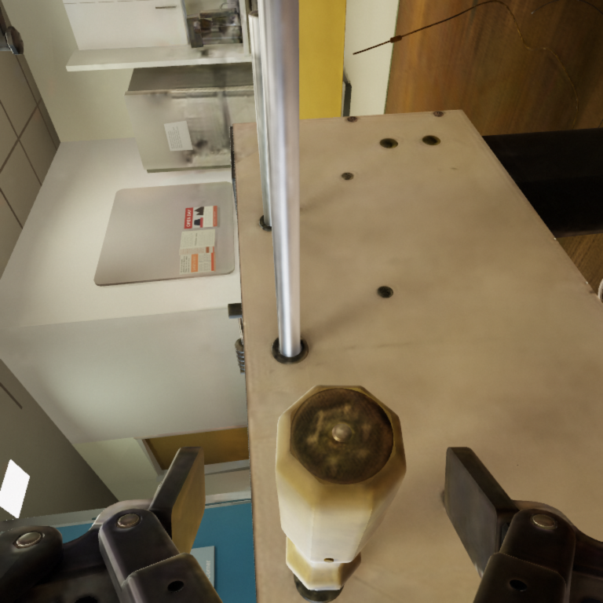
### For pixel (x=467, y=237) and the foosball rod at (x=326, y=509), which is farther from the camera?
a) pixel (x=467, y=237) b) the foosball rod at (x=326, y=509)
a

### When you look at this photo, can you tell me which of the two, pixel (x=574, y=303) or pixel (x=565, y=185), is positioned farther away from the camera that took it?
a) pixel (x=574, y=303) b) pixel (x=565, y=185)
b

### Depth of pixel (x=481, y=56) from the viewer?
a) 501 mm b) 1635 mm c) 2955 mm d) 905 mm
b

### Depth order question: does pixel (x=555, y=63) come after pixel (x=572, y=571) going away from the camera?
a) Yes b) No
a

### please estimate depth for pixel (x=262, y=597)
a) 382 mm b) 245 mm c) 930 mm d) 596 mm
b

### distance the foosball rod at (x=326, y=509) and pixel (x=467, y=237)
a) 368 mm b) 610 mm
a

